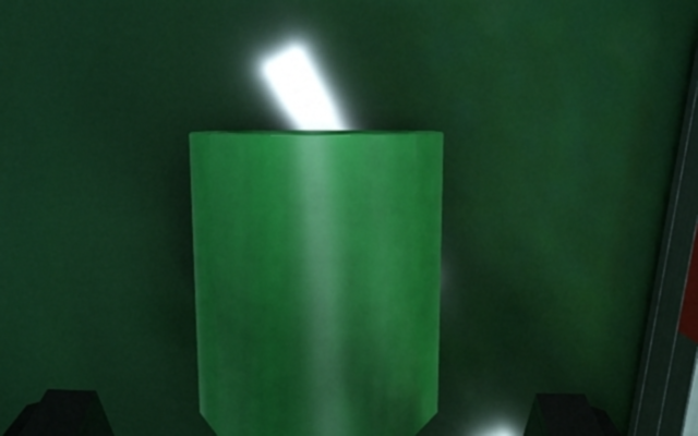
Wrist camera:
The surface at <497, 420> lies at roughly 15.5 centimetres from the camera.
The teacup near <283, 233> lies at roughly 10.0 centimetres from the camera.
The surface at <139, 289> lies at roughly 15.0 centimetres from the camera.
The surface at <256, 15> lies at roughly 14.0 centimetres from the camera.
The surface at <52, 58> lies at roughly 14.2 centimetres from the camera.
